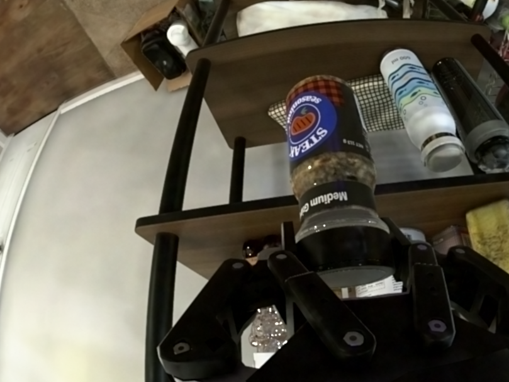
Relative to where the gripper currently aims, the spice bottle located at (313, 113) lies 1.3 cm to the left and 6.9 cm up.
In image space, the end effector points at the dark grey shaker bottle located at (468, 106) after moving up.
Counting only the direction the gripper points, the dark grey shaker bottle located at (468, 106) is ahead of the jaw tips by 27.2 cm.
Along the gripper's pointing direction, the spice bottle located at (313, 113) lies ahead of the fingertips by 1.8 cm.
